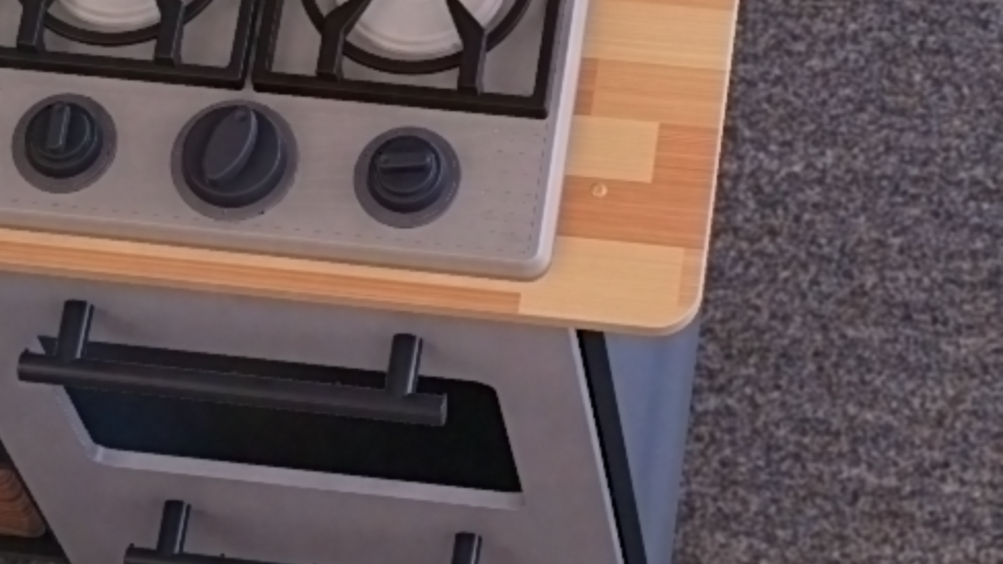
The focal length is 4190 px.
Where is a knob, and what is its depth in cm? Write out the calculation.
Position in the image: (400, 171)
Endpoints: (367, 174), (446, 174)
Span in the image = 446 - 367 = 79 px
Real span: about 3.6 cm
Depth = focal length * real span / span in the image = 4190 * 3.6 / 79 = 190.9 cm
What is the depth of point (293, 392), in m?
1.92
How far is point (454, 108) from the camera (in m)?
1.90
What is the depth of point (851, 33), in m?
2.49
